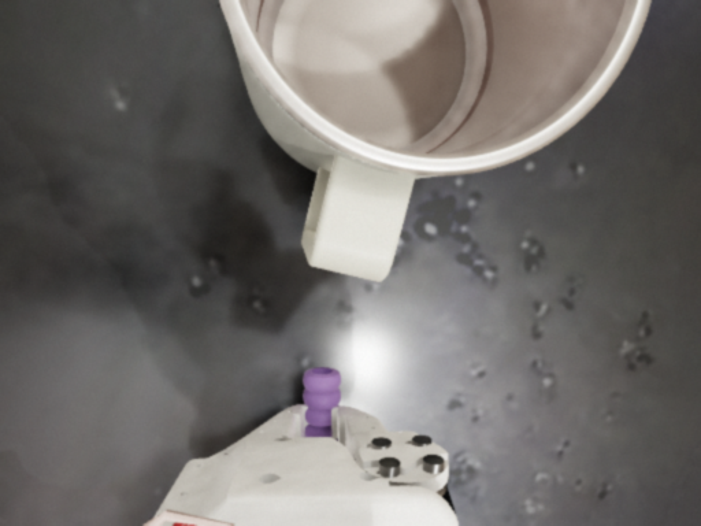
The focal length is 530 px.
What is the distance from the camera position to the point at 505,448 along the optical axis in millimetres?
226

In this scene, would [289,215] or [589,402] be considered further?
[589,402]

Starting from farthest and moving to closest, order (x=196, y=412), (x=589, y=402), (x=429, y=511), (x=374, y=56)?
1. (x=589, y=402)
2. (x=196, y=412)
3. (x=374, y=56)
4. (x=429, y=511)

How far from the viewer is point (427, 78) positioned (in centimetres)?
18.9

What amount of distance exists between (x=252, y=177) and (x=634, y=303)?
0.165 m

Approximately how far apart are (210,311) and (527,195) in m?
0.132

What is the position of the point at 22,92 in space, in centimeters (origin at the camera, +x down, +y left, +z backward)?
(-5.9, 11.3, -18.5)

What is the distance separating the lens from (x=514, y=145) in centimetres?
10.7

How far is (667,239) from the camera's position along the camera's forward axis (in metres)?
0.222

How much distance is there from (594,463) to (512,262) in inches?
3.86

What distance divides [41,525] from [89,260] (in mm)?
105

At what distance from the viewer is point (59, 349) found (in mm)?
198

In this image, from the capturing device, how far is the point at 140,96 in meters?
0.189

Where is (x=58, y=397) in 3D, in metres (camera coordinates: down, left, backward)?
(0.050, 0.109, -0.200)

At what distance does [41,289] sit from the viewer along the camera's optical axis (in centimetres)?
19.4

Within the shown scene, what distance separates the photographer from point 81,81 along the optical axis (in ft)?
0.611

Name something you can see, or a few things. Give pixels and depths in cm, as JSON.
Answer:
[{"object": "purple pen grip", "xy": [322, 391], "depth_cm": 19.3}]

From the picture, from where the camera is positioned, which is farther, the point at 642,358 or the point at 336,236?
the point at 642,358
